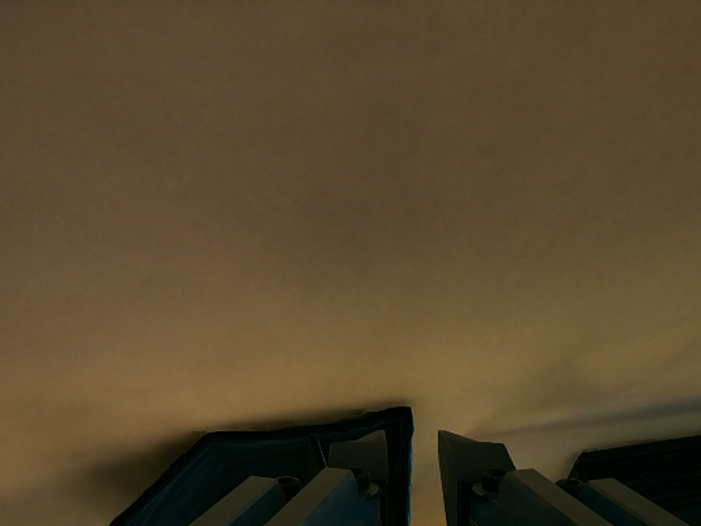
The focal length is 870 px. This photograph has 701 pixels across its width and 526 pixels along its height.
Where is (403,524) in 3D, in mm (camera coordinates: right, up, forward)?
(19, -95, 318)

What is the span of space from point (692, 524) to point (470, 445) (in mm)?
333

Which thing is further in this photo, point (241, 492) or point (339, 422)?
point (339, 422)

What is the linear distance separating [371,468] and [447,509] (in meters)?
0.029

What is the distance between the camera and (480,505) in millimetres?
159

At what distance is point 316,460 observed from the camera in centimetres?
33.4

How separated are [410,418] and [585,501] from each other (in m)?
0.192

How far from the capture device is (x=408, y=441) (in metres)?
0.332

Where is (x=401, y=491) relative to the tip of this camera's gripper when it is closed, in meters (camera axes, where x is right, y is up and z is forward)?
(0.003, -0.039, 0.093)

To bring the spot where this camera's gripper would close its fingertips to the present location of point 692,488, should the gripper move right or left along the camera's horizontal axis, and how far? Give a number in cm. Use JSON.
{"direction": "right", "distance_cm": 15.8}

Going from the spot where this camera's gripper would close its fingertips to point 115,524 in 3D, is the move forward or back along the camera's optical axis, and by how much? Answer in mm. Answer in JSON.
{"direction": "forward", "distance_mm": 87}

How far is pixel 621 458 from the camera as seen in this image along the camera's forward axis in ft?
1.502

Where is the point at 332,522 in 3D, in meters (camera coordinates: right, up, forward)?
(-0.003, -0.042, 0.141)

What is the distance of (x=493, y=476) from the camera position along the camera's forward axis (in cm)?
15.9

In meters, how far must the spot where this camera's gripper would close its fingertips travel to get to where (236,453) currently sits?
0.143

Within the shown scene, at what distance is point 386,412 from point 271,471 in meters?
0.079

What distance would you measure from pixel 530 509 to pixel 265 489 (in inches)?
1.71

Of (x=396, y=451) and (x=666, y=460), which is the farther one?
(x=666, y=460)

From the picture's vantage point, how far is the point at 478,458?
0.183 m

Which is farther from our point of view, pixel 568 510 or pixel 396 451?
pixel 396 451

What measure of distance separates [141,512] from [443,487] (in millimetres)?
163

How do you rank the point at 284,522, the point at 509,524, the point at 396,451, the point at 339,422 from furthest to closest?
the point at 396,451 → the point at 339,422 → the point at 509,524 → the point at 284,522

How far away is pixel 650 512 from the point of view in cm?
13.3

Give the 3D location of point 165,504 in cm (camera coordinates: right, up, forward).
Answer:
(-7.4, -9.6, 34.4)

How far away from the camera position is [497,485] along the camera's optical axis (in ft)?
0.520

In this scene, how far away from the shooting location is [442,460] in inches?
8.33

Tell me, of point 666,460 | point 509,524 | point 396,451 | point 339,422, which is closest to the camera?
point 509,524
